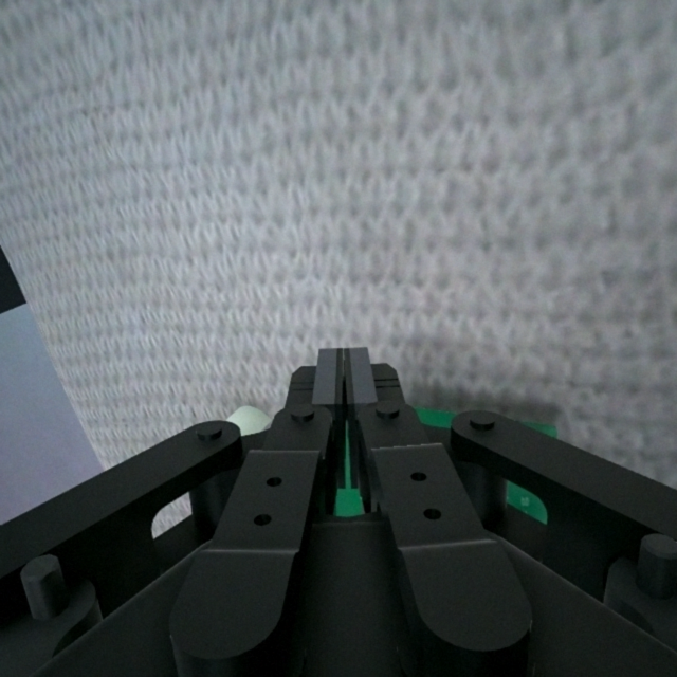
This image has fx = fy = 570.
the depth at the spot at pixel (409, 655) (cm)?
6.3
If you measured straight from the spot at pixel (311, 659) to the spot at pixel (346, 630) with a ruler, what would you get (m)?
0.006
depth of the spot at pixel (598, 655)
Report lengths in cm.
6.4
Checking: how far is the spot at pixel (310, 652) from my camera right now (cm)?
6.6
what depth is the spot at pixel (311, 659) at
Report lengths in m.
0.065
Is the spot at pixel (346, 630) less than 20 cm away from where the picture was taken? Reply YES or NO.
YES
